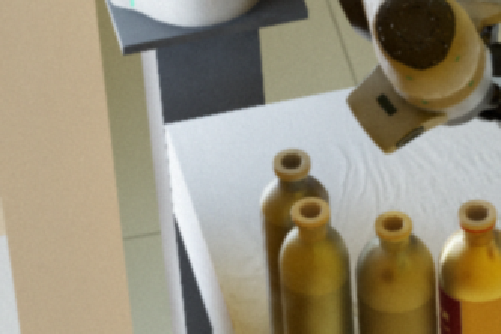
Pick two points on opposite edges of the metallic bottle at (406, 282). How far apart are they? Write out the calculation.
True size ~ 7.1 cm
Edge pixels: (356, 282), (435, 282)
Apparent size = 435 - 356 = 79 px
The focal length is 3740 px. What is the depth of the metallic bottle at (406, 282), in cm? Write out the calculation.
Distance = focal length * true size / apparent size = 3740 * 7.1 / 79 = 336.1 cm
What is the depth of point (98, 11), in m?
5.13
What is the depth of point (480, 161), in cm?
366.3
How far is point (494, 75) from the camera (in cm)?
350.2
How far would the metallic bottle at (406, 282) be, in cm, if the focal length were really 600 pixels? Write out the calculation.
Distance = focal length * true size / apparent size = 600 * 7.1 / 79 = 53.9 cm
